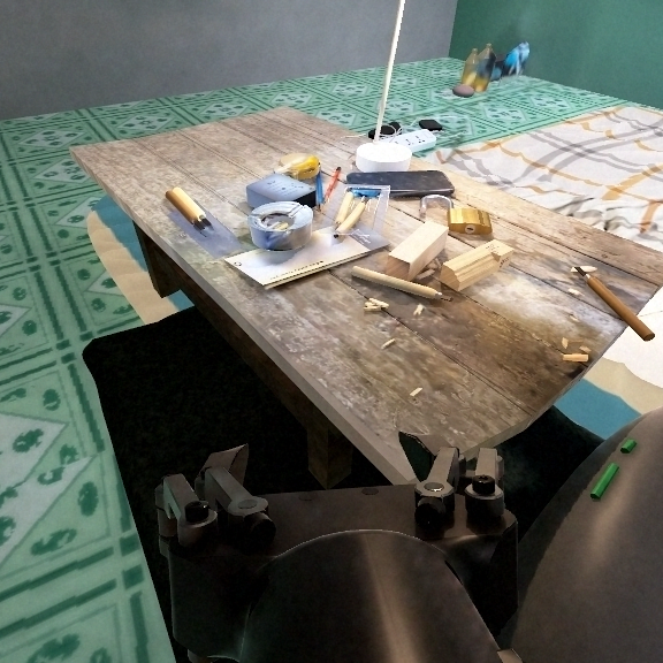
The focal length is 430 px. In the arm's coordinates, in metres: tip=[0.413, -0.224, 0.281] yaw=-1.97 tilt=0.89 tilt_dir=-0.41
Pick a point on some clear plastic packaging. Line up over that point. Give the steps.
Clear plastic packaging: pixel (357, 231)
Going straight down, the gripper lands at: (322, 634)
Offset right in the picture ≈ 0.077 m
Offset up in the picture ≈ 0.384 m
Picture right, in the arm's axes = (cos(yaw), sin(yaw)) = (cos(-1.97), sin(-1.97)) = (-0.389, -0.921)
Picture up, in the arm's axes = (-sin(yaw), cos(yaw)) = (0.921, -0.389)
Move = offset right × picture right + offset up × picture up = 0.077 × (-0.389, -0.921) + 0.384 × (0.921, -0.389) = (0.324, -0.220) m
Goal = tip + move = (0.413, -0.224) + (0.324, -0.220) = (0.737, -0.444) m
Length of the move = √(0.324² + (-0.220)²) = 0.392 m
Lined up already (within 0.02 m)? 0.392 ≥ 0.02, so no
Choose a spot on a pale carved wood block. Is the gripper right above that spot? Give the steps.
Pale carved wood block: pixel (462, 266)
Going straight down, the gripper lands at: (322, 634)
Offset right in the picture ≈ 0.190 m
Offset up in the picture ≈ 0.290 m
Picture right, in the arm's axes = (cos(yaw), sin(yaw)) = (cos(-1.97), sin(-1.97)) = (-0.389, -0.921)
Picture up, in the arm's axes = (-sin(yaw), cos(yaw)) = (0.921, -0.389)
Move = offset right × picture right + offset up × picture up = 0.190 × (-0.389, -0.921) + 0.290 × (0.921, -0.389) = (0.193, -0.288) m
Goal = tip + move = (0.413, -0.224) + (0.193, -0.288) = (0.606, -0.512) m
Length of the move = √(0.193² + (-0.288)²) = 0.347 m
Lined up (within 0.02 m)? 0.347 ≥ 0.02, so no
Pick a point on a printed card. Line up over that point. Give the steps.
Printed card: pixel (295, 260)
Going straight down, the gripper lands at: (322, 634)
Offset right in the picture ≈ -0.009 m
Offset up in the picture ≈ 0.347 m
Picture right, in the arm's axes = (cos(yaw), sin(yaw)) = (cos(-1.97), sin(-1.97)) = (-0.389, -0.921)
Picture up, in the arm's axes = (-sin(yaw), cos(yaw)) = (0.921, -0.389)
Move = offset right × picture right + offset up × picture up = -0.009 × (-0.389, -0.921) + 0.347 × (0.921, -0.389) = (0.323, -0.127) m
Goal = tip + move = (0.413, -0.224) + (0.323, -0.127) = (0.736, -0.351) m
Length of the move = √(0.323² + (-0.127)²) = 0.347 m
Lined up already (within 0.02 m)? 0.347 ≥ 0.02, so no
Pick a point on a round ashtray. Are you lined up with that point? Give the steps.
Round ashtray: pixel (284, 223)
Going straight down, the gripper lands at: (322, 634)
Offset right in the picture ≈ -0.019 m
Offset up in the picture ≈ 0.416 m
Picture right, in the arm's axes = (cos(yaw), sin(yaw)) = (cos(-1.97), sin(-1.97)) = (-0.389, -0.921)
Picture up, in the arm's axes = (-sin(yaw), cos(yaw)) = (0.921, -0.389)
Move = offset right × picture right + offset up × picture up = -0.019 × (-0.389, -0.921) + 0.416 × (0.921, -0.389) = (0.391, -0.144) m
Goal = tip + move = (0.413, -0.224) + (0.391, -0.144) = (0.804, -0.368) m
Length of the move = √(0.391² + (-0.144)²) = 0.417 m
Lined up (within 0.02 m)? 0.417 ≥ 0.02, so no
